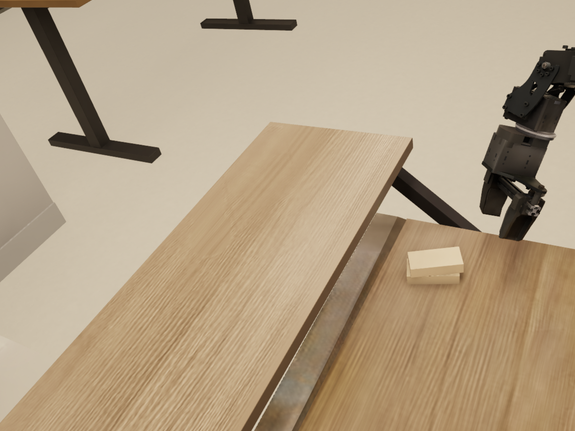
The camera is separated from the wooden block @ (437,278) by 0.657 meters.
The distance from the camera to pixel (432,316) comes out to 0.630 meters.
Measured in 3D, the distance from the wooden block @ (437,278) to pixel (432,316) is 0.050 meters.
The z-distance from the camera to pixel (212,274) is 0.557 meters.
In this image, the depth of pixel (246,167) is roughly 0.689 meters.
The estimated distance from pixel (168,250) to pixel (246,167) is 0.153 meters.
